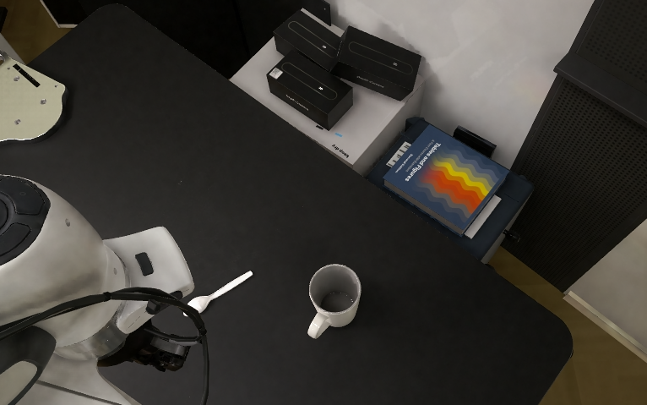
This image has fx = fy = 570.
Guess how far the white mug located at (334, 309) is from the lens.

roughly 3.4 feet

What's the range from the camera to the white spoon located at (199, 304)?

roughly 3.4 feet

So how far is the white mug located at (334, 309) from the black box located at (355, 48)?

roughly 2.2 feet

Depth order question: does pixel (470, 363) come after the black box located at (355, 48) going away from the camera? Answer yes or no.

no

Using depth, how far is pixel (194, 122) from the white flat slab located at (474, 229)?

roughly 2.3 feet

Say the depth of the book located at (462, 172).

roughly 4.6 feet

